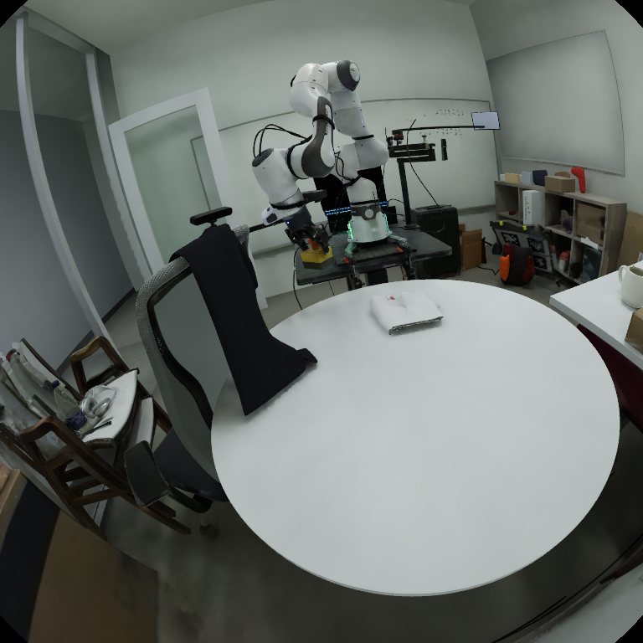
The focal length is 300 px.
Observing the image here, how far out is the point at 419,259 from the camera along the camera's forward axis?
104.3cm

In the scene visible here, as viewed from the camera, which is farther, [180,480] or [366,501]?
[180,480]

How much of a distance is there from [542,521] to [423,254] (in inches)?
36.63

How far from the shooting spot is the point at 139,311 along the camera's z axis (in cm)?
44.6

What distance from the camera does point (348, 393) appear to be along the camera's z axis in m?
0.59

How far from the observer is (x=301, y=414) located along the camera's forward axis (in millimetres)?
566

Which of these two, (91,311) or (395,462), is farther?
(91,311)

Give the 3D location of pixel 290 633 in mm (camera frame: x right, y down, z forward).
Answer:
(-102, 1042, 609)

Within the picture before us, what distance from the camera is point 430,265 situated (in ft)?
8.42

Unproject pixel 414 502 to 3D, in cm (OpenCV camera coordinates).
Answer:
(13.3, 25.8, 35.9)

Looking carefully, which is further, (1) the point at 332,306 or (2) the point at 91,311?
(2) the point at 91,311

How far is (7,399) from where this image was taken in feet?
2.13

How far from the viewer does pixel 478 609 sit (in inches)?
21.68

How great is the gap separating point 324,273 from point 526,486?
0.89 m

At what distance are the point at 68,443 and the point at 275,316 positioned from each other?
6.927 ft

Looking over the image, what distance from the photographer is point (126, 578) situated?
63.7cm

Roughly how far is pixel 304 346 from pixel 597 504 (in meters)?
1.32
